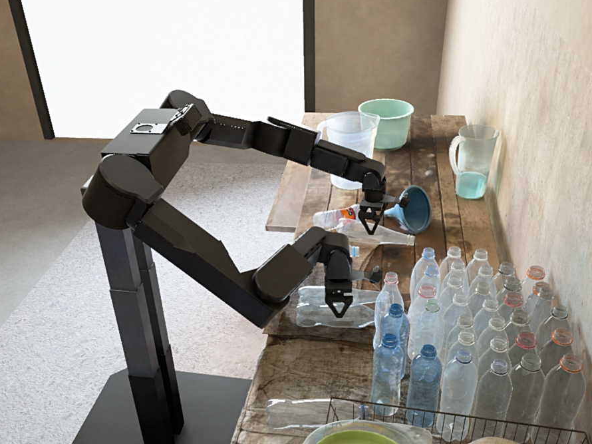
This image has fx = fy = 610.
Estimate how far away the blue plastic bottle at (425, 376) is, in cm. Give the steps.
Actual span: about 5.9 cm
Endpoints: (410, 374), (440, 378)
Span in the image = sqrt((440 - 410)^2 + (378 - 374)^2) = 30 px
Depth = focal length * actual span / span in the image = 610 * 5.9 / 30 = 120.0 cm
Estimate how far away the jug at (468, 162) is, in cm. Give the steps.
Actual span: about 24.7 cm
Endpoints: (461, 196), (478, 124)
Span in the image = sqrt((478 - 461)^2 + (196 - 124)^2) = 74 px
Depth = focal length * actual span / span in the image = 610 * 24.7 / 74 = 203.6 cm
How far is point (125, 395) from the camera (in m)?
2.175
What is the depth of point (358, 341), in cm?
153.9
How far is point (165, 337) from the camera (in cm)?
182.1
